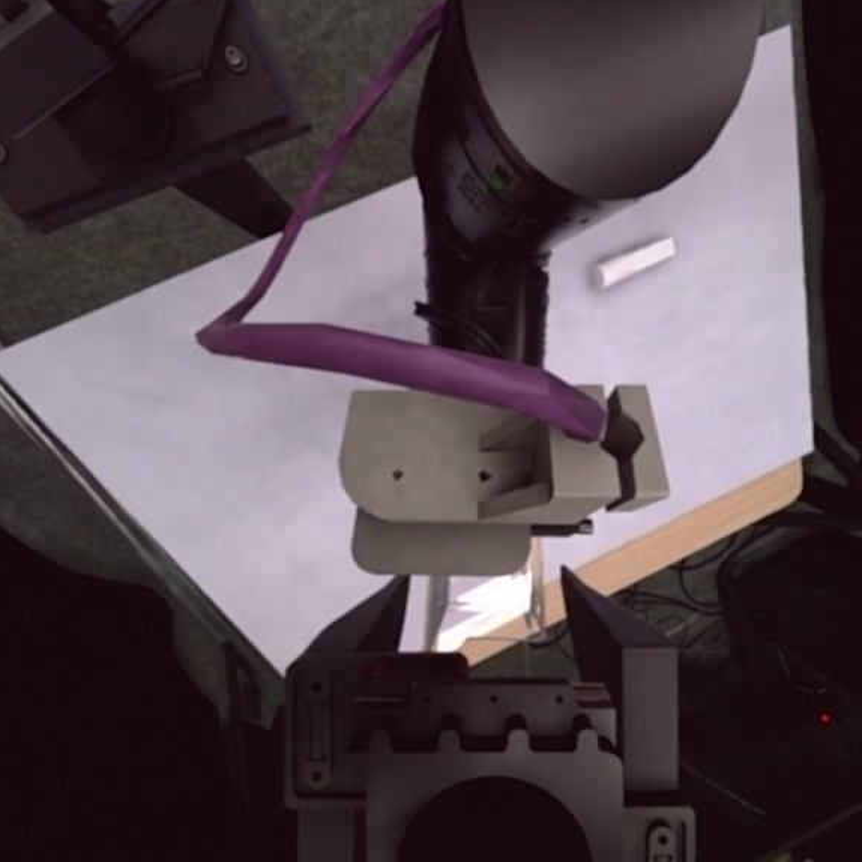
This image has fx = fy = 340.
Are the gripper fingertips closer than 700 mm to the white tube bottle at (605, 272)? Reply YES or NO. YES
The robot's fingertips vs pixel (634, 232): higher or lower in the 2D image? In the 2D image, the robot's fingertips appear lower than pixel (634, 232).
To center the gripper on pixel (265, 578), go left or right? From what I can see, left.
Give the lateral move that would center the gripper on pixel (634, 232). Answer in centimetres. Roughly 16.2 cm to the right.
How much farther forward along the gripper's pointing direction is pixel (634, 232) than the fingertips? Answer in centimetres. About 16.1 cm, forward only.
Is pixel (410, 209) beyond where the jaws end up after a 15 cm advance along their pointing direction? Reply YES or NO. NO
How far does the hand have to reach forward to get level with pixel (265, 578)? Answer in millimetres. 189 mm forward.
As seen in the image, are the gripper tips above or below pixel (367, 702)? In the image, the gripper tips are above pixel (367, 702).
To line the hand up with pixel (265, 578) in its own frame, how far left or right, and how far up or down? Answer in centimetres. Go 24.8 cm to the left and 7.8 cm down.
